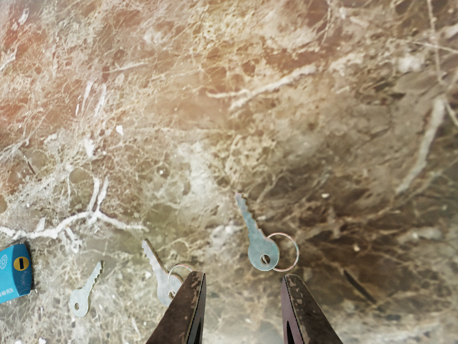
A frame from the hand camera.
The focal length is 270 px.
Q: How far is the spot at (x=414, y=60) from the end effector fingertips? (in centimeters) Digits only.
A: 11.6
Q: In the gripper's own coordinates, how far up or down is the spot at (x=428, y=35) from its approach axis? (in centimeters) Digits only. Use signs: + is up.
A: +7.4
Q: Relative to my gripper, is the spot at (x=442, y=36) on the left or the right?
A: right
